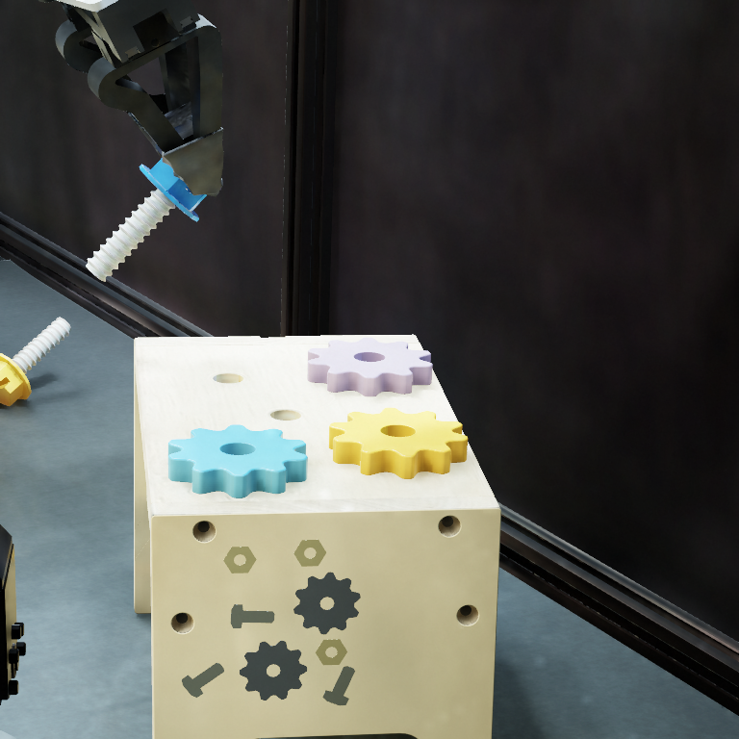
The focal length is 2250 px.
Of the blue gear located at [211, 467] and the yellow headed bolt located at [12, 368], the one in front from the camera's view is the blue gear.
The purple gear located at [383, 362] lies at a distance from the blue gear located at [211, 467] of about 14.3 cm.
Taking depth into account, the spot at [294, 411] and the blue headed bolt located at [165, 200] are 12.0 cm apart.
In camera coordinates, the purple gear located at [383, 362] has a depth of 94.3 cm.
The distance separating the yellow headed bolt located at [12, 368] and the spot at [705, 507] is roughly 45.5 cm.
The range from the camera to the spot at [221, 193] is 132.6 cm.
